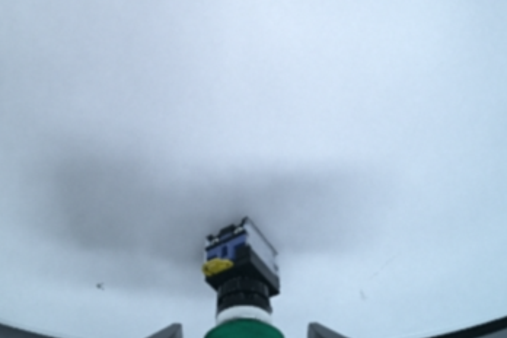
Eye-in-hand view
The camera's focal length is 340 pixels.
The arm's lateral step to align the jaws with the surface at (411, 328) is 15.9cm to the right.
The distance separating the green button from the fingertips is 2.0cm.
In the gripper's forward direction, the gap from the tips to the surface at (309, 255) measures 6.3cm.
